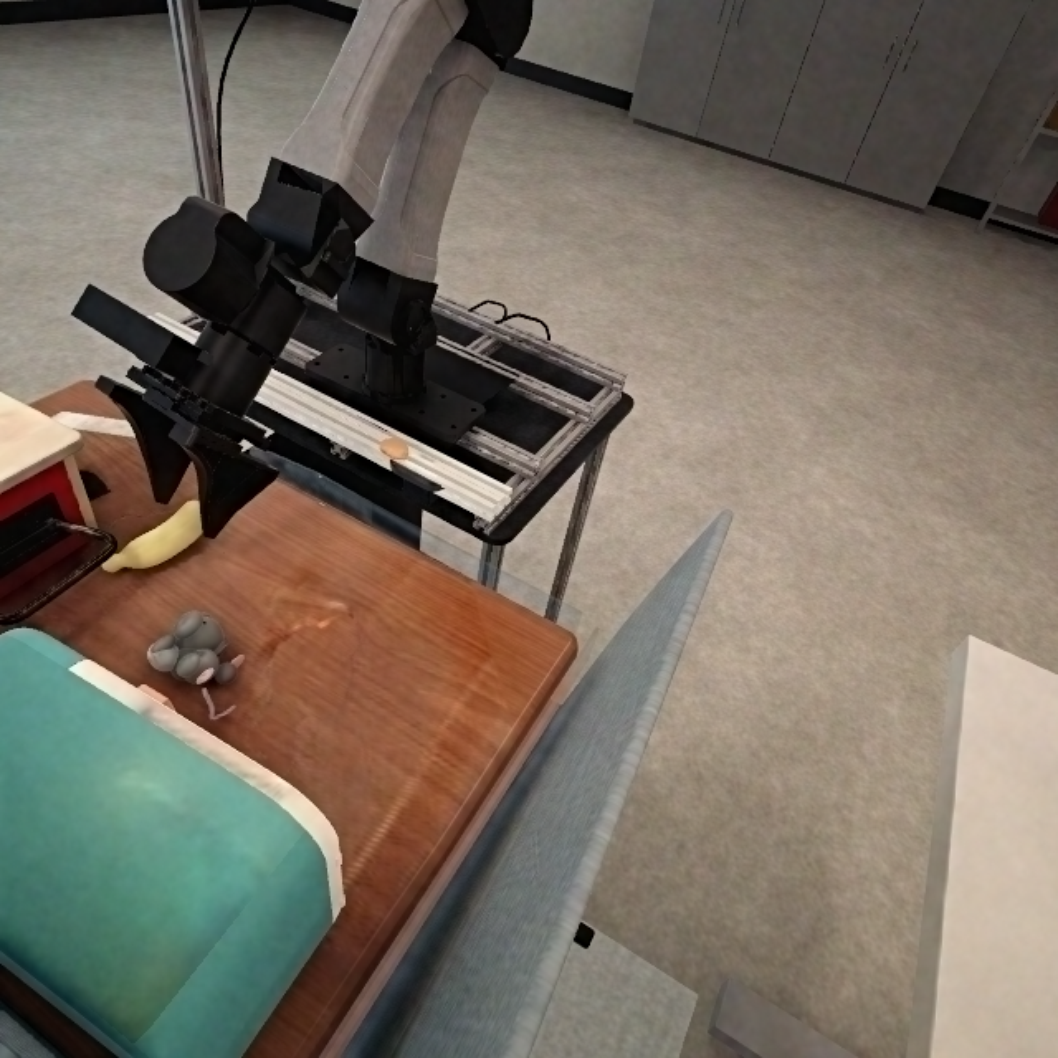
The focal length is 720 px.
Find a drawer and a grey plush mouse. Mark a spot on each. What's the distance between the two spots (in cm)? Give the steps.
Drawer: at (47, 529), depth ~ 55.4 cm
Grey plush mouse: at (181, 647), depth ~ 52.1 cm
Gap in the image plane ~ 14.5 cm
Depth gap = 55.4 - 52.1 = 3.3 cm
Straight-line distance = sqrt(gap in the image plane**2 + depth gap**2) = sqrt(14.5**2 + 3.3**2) = 14.9 cm
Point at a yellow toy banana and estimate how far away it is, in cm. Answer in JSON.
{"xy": [164, 549], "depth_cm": 59.1}
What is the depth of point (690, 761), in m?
1.311
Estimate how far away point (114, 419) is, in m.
0.727
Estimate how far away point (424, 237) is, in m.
0.670
